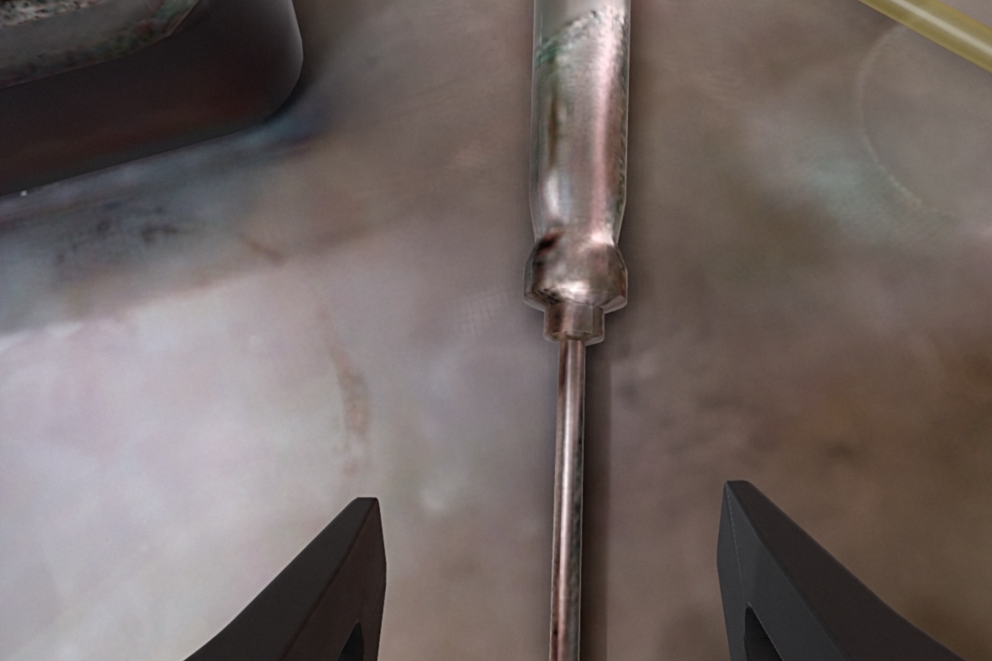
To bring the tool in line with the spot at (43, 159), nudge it left.
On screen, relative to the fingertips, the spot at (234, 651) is lower.
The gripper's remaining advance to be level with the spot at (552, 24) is 13 cm.
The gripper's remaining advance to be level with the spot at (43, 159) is 11 cm.
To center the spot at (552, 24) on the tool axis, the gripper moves 0 cm right and 4 cm up.
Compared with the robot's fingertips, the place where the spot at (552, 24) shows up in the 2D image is higher.
